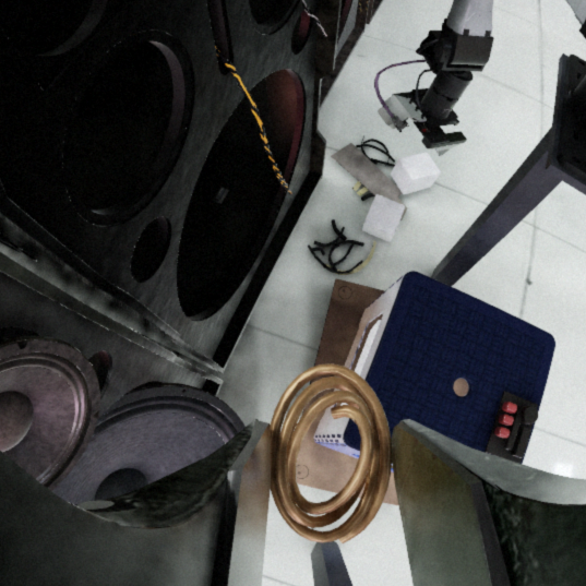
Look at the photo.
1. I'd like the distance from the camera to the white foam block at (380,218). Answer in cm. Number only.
89
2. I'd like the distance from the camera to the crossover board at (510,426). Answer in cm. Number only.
49
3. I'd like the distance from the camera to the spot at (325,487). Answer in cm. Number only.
73
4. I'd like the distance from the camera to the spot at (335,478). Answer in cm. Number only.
73
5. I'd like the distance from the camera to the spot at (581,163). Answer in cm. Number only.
34
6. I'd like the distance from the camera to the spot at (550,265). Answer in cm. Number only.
93
